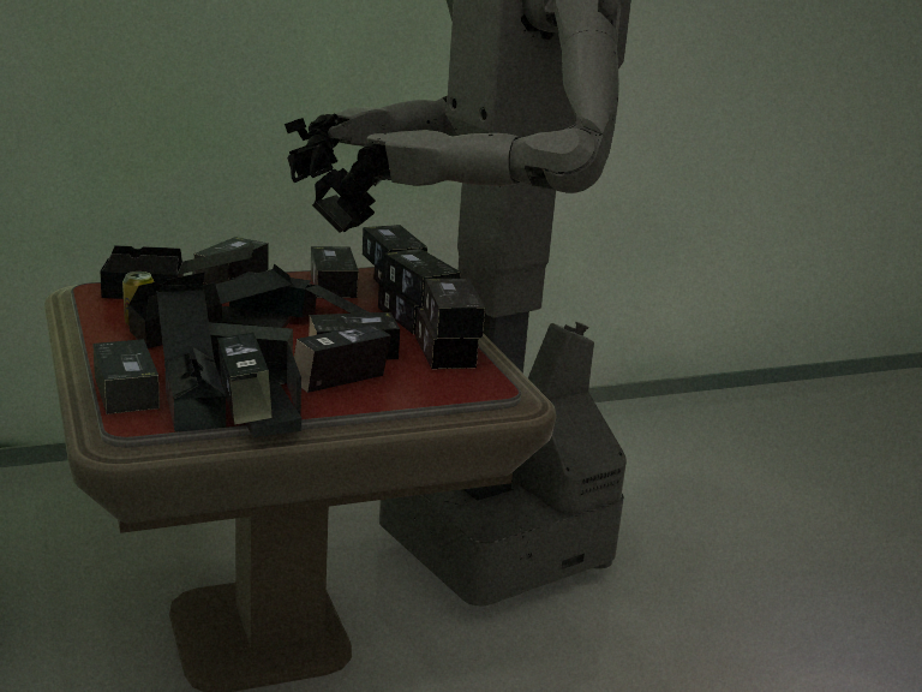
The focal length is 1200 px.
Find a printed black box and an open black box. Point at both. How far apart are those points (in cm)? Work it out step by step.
Printed black box: pixel (317, 365), depth: about 234.9 cm
Open black box: pixel (192, 346), depth: about 234.5 cm
Gap across the image: about 24.7 cm
Depth gap = 234.9 - 234.5 = 0.4 cm
Distance = sqrt(gap across the image^2 + depth gap^2) = sqrt(24.7^2 + 0.4^2) = 24.7 cm
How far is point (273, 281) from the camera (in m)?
2.681
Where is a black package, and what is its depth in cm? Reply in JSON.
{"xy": [328, 263], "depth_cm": 288.6}
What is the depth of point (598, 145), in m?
2.317
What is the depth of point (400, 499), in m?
3.222
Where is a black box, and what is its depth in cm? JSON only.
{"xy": [282, 419], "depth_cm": 220.8}
